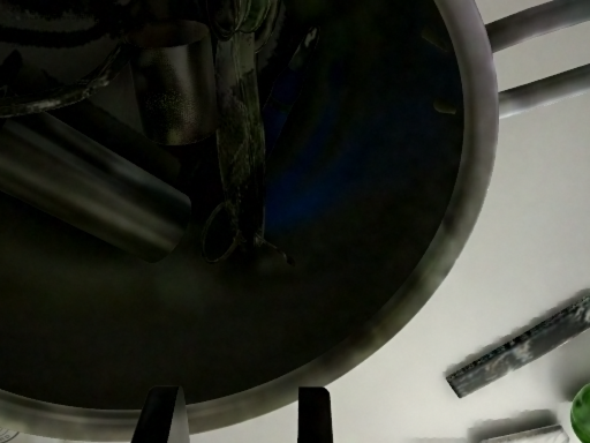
lens-to-dark metallic cylinder at column 76, row 172 distance (inches): 8.6
the utensil at column 247, row 201 to the dark metallic cylinder at column 76, row 172 straight line (inches): 2.5
closer one (the dark snack bar at column 562, row 324, the small metallic container at column 166, row 110): small metallic container
